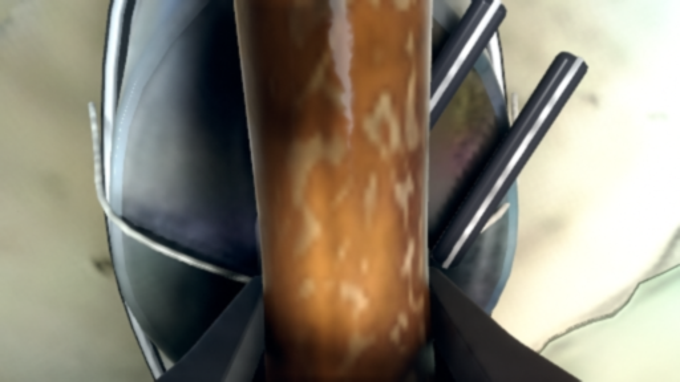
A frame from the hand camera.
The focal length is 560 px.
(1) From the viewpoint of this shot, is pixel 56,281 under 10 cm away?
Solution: No
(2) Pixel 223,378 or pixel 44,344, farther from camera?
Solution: Pixel 44,344
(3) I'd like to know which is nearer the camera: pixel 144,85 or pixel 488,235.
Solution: Pixel 144,85
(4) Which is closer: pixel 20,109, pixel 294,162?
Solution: Pixel 294,162
